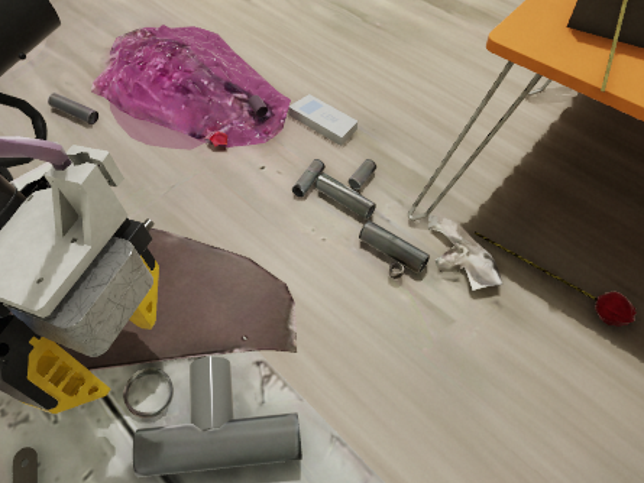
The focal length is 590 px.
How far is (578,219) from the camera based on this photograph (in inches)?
32.82

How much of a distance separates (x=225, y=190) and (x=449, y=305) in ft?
1.148

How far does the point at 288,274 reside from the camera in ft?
2.520

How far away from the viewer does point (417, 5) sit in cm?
112.1

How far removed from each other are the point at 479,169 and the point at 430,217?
4.91 inches

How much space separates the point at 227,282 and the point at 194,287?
25 millimetres

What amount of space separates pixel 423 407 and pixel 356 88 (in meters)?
0.537

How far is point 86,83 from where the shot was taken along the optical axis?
97.2 cm

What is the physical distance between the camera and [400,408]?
0.674 m

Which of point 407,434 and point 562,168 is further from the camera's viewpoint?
point 562,168

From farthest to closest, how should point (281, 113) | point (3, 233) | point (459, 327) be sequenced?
point (281, 113)
point (459, 327)
point (3, 233)

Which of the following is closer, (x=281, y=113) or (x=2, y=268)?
(x=2, y=268)

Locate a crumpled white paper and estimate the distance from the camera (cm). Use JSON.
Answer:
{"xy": [478, 261], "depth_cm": 75.1}

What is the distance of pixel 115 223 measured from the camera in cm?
22.8

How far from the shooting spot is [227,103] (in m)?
0.915

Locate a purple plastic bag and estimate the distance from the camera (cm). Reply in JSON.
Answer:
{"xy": [157, 96], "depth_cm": 90.0}

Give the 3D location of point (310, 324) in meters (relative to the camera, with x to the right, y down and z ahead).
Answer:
(-0.015, 0.101, 0.728)

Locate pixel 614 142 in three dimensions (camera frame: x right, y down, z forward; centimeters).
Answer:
(44.6, -15.3, 92.0)

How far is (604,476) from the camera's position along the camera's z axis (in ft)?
2.108
